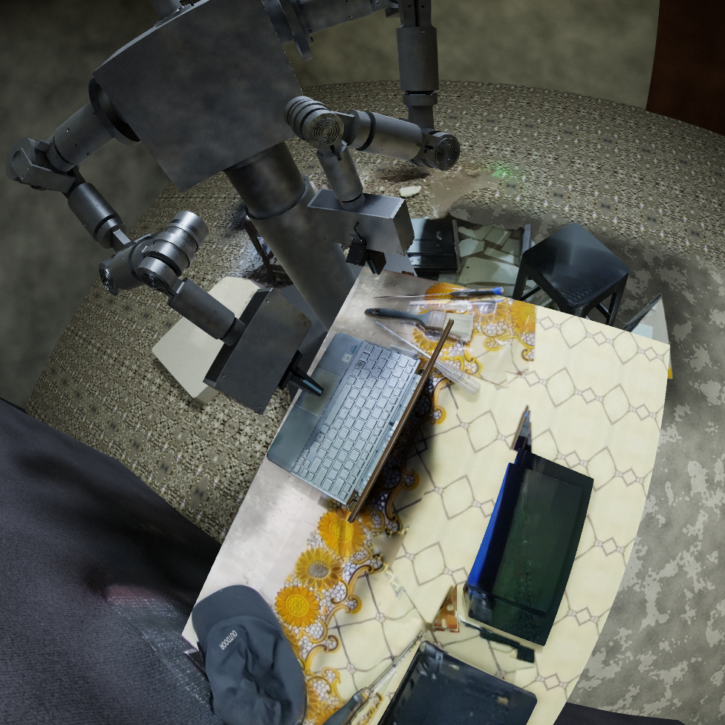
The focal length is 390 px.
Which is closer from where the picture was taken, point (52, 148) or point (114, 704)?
point (114, 704)

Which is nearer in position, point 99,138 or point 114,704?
point 114,704

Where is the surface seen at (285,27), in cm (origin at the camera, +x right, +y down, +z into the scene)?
(-12.5, -53.4, 46.1)

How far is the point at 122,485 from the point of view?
1473mm

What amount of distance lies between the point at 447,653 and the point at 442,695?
6.9 centimetres

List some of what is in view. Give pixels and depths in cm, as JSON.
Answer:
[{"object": "paintbrush", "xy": [463, 333], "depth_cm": 66.1}, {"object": "dark grey cap", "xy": [246, 673], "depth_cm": 47.7}, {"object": "clear handled screwdriver", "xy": [474, 388], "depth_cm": 60.2}]

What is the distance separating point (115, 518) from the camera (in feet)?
3.416

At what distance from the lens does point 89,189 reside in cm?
58.1

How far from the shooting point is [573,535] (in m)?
0.465

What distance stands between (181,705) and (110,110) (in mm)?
1039

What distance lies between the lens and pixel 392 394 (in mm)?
631

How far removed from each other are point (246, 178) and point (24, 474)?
104.6 centimetres

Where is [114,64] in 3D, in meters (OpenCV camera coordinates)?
(-0.380, -0.449, 0.392)

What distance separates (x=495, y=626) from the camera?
1.445 ft

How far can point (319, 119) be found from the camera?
41.4 centimetres

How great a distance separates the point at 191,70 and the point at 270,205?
32.9 centimetres

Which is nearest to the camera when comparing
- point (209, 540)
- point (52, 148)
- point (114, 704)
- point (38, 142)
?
point (114, 704)

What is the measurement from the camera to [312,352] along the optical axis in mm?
1328
